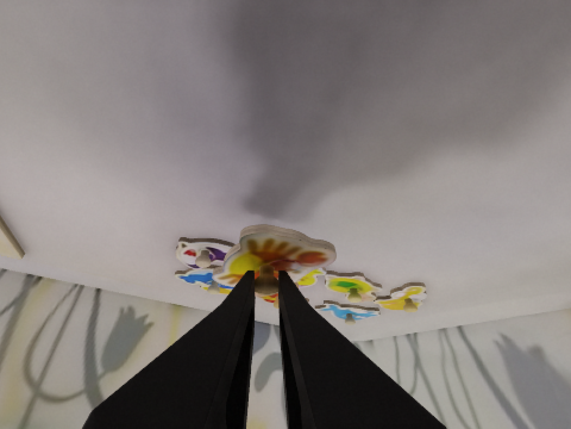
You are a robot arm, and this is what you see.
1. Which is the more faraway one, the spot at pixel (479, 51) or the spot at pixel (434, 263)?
The spot at pixel (434, 263).
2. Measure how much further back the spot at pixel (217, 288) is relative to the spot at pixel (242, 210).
8.0 centimetres.
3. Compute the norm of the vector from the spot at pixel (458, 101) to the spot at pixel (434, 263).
14.3 centimetres.
